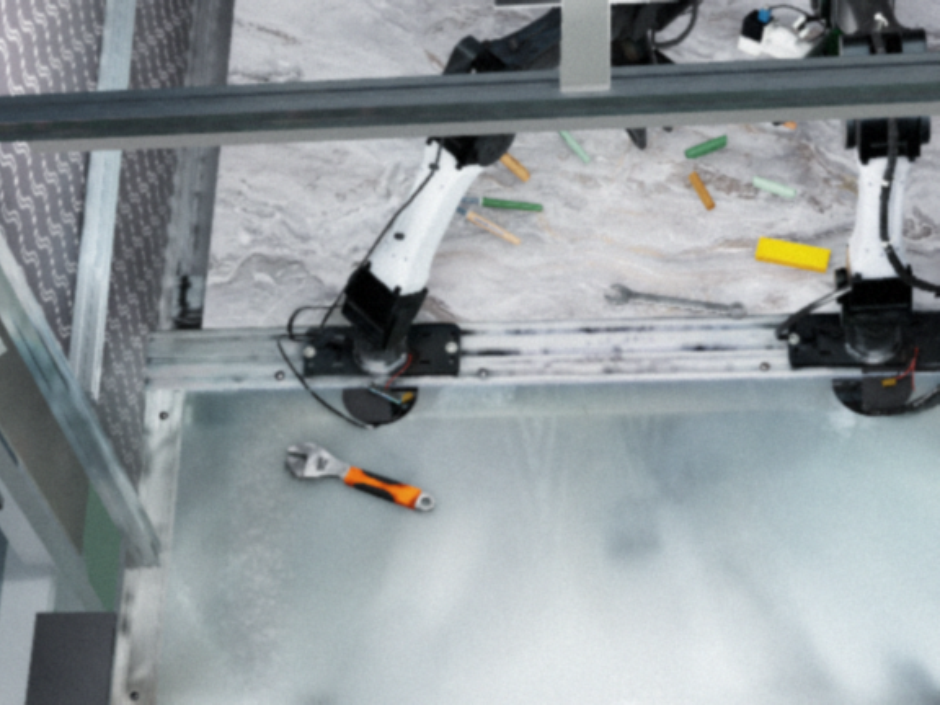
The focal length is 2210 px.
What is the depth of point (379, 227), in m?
2.92
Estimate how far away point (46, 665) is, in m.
2.69
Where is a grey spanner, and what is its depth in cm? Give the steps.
Pixel: (679, 302)
Opposite edges: (621, 295), (747, 310)
Size in the image = sqrt((747 - 621)**2 + (310 - 295)**2) = 127 px
Physical size ~ 15.8 cm
Depth = focal length * physical size / size in the image = 2210 * 15.8 / 127 = 274.9 cm
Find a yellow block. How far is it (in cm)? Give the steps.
Pixel: (784, 257)
Opposite edges: (757, 248), (828, 261)
Size in the image = sqrt((828 - 757)**2 + (261 - 248)**2) = 72 px
Physical size ~ 9.0 cm
Depth = focal length * physical size / size in the image = 2210 * 9.0 / 72 = 276.2 cm
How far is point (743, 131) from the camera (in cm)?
290.0
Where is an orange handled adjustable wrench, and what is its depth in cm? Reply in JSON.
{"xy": [323, 461], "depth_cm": 274.7}
